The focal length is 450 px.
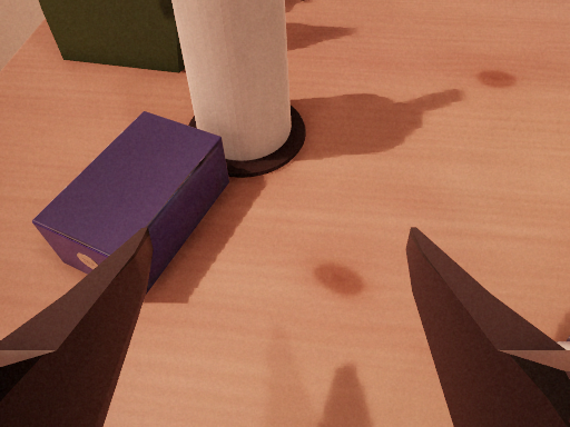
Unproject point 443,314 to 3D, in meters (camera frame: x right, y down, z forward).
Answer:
(0.045, 0.028, 0.128)

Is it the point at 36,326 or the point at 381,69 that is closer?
the point at 36,326

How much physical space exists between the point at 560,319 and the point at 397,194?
0.399 ft

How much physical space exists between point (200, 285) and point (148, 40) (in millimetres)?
232

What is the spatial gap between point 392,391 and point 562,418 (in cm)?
16.1

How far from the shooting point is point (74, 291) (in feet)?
0.398

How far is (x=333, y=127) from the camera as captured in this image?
1.173ft

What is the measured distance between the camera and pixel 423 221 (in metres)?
0.299

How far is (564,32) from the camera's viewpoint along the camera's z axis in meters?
0.431

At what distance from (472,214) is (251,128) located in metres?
0.159

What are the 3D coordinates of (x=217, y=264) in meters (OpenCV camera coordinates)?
(-0.042, 0.032, 0.283)

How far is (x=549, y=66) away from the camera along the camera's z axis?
399 millimetres

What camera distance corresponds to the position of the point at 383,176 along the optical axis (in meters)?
0.325

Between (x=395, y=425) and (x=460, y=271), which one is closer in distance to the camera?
(x=460, y=271)

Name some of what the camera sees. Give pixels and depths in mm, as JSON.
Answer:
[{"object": "coaster", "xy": [298, 126], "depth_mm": 353}, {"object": "small dark blue box", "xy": [158, 178], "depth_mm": 268}]

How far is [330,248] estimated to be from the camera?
0.288m

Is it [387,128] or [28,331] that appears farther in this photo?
[387,128]

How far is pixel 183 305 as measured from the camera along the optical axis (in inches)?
10.48
